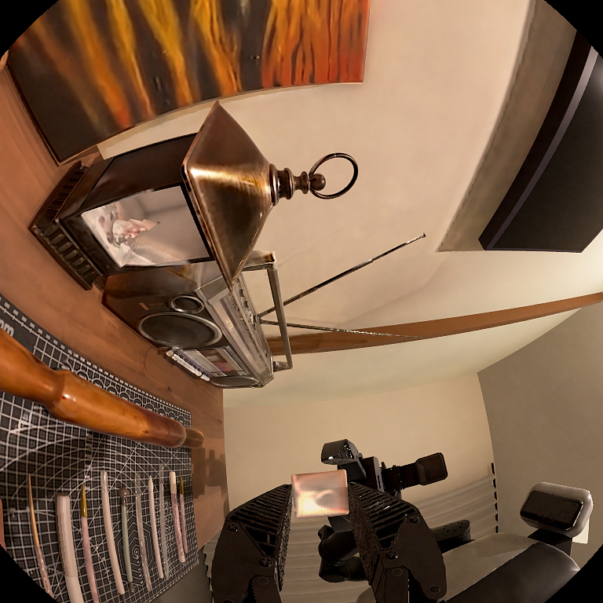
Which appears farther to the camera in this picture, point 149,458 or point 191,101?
point 149,458

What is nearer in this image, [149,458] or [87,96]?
[87,96]

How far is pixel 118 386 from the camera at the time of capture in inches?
9.65

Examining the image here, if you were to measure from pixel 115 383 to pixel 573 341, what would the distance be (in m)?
2.112

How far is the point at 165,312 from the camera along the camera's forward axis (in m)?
0.263

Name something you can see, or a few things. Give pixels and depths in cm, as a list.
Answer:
- wooden rolling pin (23, 365): 9.7 cm
- bronze lantern (190, 216): 23.8 cm
- small shiny square block (325, 489): 12.4 cm
- grey boombox radio (199, 338): 33.1 cm

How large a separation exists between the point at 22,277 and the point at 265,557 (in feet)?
0.794

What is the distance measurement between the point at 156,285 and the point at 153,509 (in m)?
0.284

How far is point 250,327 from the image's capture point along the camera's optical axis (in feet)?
1.252

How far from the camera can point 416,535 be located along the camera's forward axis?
0.235 feet

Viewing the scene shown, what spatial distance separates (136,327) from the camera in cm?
29.1

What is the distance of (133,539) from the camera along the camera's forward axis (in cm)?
17.1

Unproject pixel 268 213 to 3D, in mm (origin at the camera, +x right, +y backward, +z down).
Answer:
(-26, -201, -69)

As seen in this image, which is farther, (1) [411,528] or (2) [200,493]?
(2) [200,493]

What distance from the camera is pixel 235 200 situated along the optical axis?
0.160m

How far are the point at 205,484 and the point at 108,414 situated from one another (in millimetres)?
372

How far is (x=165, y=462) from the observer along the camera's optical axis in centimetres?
30.5

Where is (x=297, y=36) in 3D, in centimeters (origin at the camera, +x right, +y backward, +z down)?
(-0.4, -14.0, -21.6)
